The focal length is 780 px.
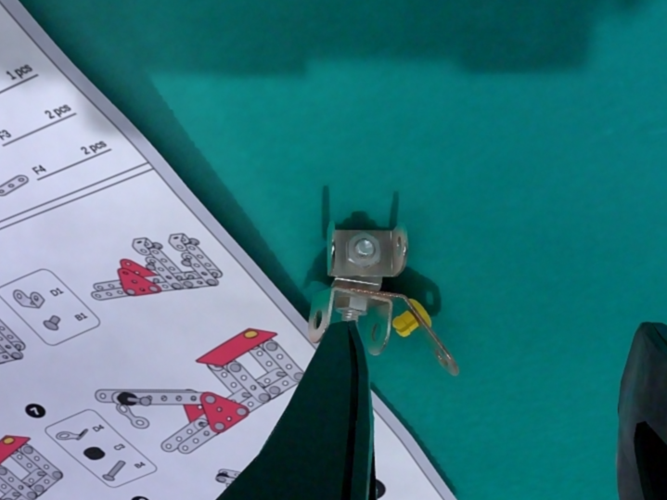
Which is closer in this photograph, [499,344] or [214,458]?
[499,344]

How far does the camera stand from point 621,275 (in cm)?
16.4

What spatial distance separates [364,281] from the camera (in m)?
0.155

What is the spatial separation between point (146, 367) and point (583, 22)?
0.117m

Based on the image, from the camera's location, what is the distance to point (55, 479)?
200mm

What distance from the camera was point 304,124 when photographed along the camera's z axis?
145 millimetres

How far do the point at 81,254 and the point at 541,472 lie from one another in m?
0.126

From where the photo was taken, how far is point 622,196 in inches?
6.04

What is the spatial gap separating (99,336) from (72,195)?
1.62 inches

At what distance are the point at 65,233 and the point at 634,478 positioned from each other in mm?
111

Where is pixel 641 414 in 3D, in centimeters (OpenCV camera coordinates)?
(3.5, 1.9, 8.9)

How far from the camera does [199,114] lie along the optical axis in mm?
144

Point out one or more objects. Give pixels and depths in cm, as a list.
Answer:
- metal bracket assembly [358, 262]: 15.2 cm

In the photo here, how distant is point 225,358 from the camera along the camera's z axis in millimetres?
174

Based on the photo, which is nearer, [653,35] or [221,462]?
[653,35]

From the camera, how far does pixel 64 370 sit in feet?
0.586

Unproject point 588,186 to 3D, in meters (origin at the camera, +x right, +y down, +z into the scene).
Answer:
(0.050, -0.012, 0.152)

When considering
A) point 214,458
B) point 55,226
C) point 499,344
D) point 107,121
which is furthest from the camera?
point 214,458
